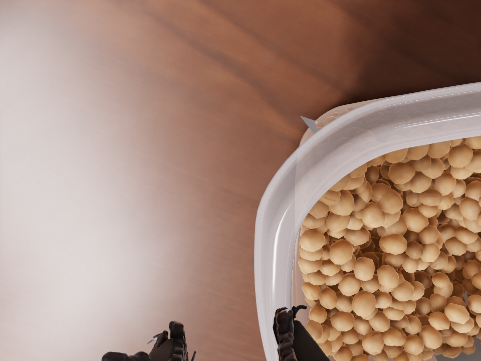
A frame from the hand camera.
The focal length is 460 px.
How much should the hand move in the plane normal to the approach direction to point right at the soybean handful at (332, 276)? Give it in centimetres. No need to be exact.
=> Right 4 centimetres; down 2 centimetres.
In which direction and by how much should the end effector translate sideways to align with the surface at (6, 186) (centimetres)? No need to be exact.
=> Left 9 centimetres.
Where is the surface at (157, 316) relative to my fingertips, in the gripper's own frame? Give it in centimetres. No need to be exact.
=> Left 3 centimetres; down 8 centimetres; forward 11 centimetres.
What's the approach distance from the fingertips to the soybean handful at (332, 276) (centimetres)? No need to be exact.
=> Roughly 5 centimetres.
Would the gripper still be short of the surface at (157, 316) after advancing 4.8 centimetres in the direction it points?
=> Yes.
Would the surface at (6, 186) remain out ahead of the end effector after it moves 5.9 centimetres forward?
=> Yes.
